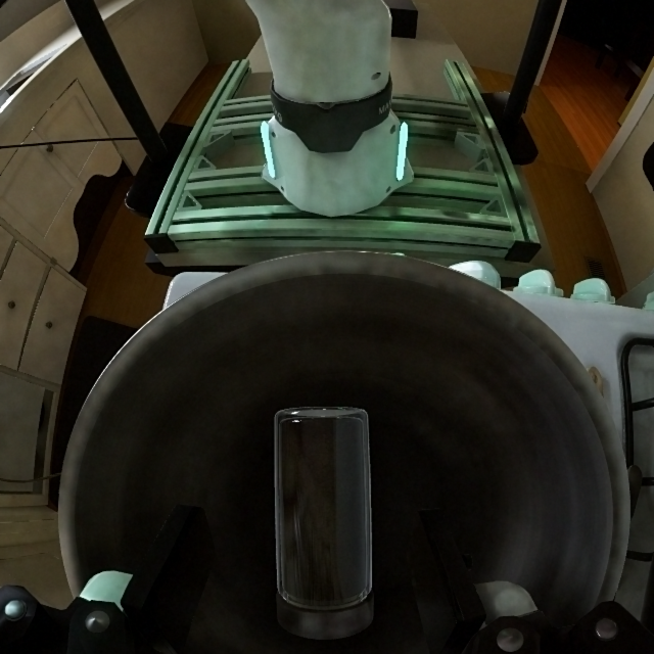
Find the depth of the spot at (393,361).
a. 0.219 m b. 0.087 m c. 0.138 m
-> c. 0.138 m
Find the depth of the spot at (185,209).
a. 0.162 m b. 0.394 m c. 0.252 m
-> b. 0.394 m
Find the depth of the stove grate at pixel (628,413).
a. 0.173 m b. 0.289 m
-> a. 0.173 m
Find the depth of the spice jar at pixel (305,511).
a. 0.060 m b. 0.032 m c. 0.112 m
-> c. 0.112 m
